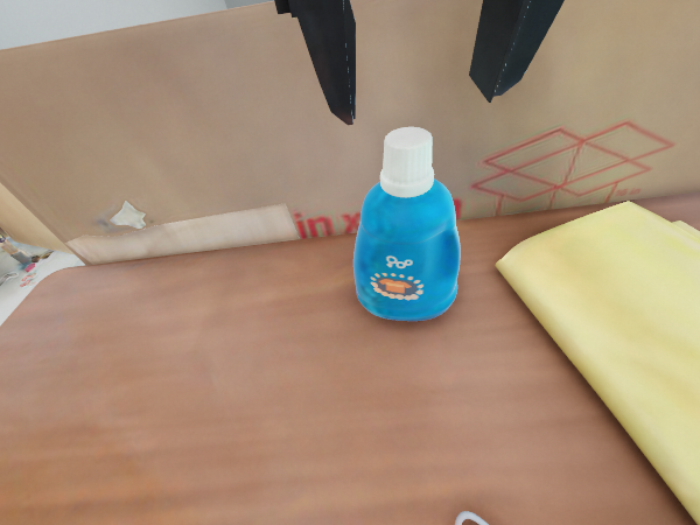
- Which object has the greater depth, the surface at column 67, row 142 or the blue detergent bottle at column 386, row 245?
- the surface at column 67, row 142
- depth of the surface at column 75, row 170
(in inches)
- 8.6 inches
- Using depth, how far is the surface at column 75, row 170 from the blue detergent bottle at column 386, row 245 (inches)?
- 10.1 inches
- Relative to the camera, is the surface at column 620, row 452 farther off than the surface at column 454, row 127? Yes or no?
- no
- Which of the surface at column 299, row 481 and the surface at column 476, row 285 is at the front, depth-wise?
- the surface at column 299, row 481
